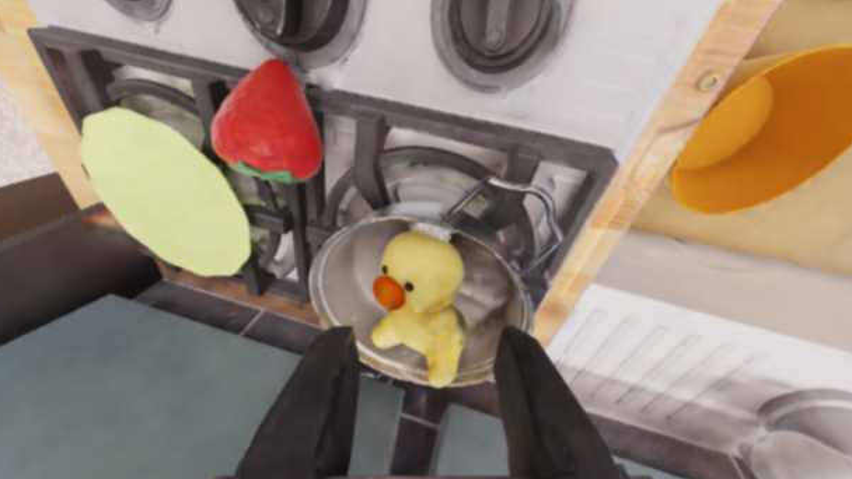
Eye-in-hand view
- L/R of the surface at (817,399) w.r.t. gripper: right
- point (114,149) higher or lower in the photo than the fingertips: higher
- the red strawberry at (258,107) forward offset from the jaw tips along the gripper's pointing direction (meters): 0.05
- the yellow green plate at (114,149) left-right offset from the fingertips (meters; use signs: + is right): -0.16
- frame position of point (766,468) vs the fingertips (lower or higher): lower
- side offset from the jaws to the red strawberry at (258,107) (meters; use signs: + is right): -0.06
